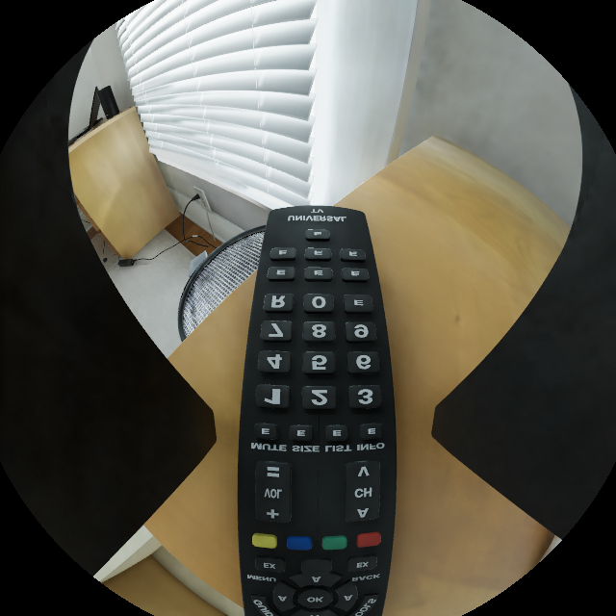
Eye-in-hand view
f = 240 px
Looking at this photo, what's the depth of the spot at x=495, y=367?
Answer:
42 mm
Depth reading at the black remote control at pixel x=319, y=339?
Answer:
76 mm
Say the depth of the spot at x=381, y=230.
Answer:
137 mm
